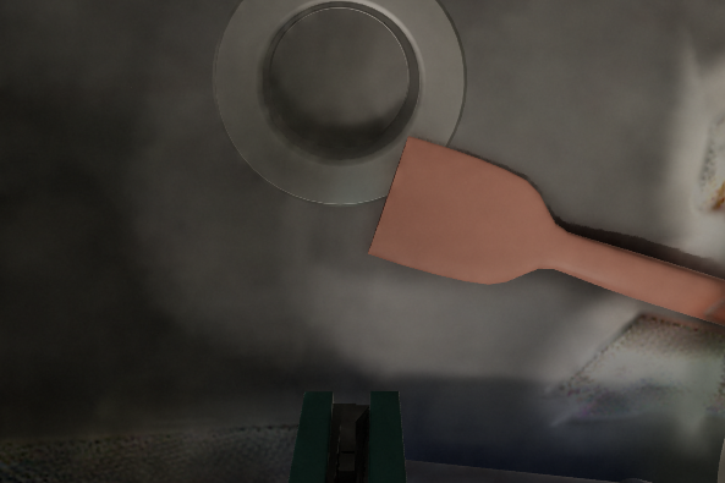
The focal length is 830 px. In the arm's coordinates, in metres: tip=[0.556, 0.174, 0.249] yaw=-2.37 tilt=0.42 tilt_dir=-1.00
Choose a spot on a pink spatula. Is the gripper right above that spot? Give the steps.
Pink spatula: pixel (428, 229)
Spot straight below the gripper: (332, 200)
Error right in the image ≈ 0.033 m
Error up in the image ≈ -0.010 m
Image right, in the arm's axes = (cos(yaw), sin(yaw)) = (cos(-2.37), sin(-2.37)) = (-0.717, -0.697)
Image up, in the arm's axes = (-sin(yaw), cos(yaw)) = (0.697, -0.717)
Move = error right · image right + error up · image up = 0.033 · (-0.717, -0.697) + (-0.010) · (0.697, -0.717) = (-0.031, -0.016) m
New position = tip + move = (0.556, 0.174) + (-0.031, -0.016) = (0.525, 0.158) m
Distance to move = √((-0.031)² + (-0.016)²) = 0.035 m
Lined up (within 0.02 m)? 0.035 ≥ 0.02, so no
